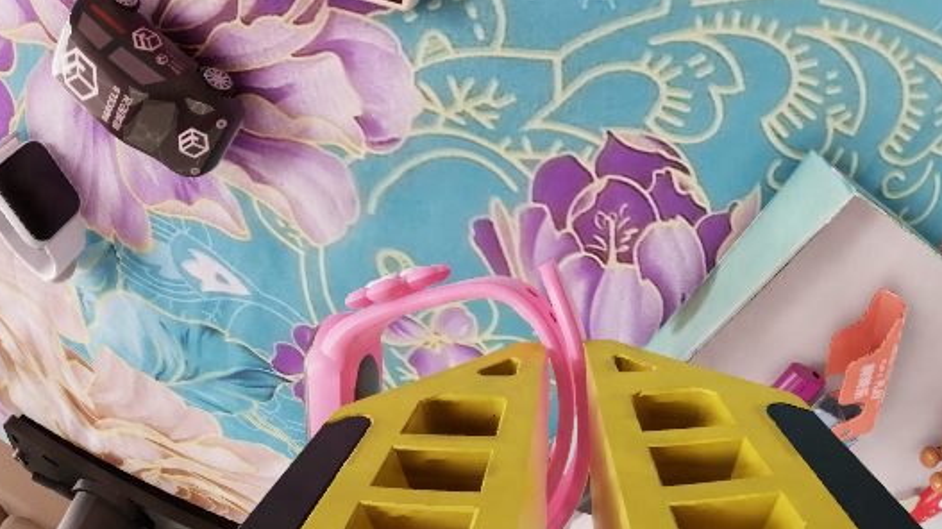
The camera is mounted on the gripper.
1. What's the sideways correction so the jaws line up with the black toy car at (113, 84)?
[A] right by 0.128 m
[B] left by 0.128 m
[B] left by 0.128 m
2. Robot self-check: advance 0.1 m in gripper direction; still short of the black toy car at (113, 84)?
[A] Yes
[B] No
[B] No
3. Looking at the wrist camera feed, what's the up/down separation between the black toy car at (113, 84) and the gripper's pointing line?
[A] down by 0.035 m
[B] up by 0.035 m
[B] up by 0.035 m
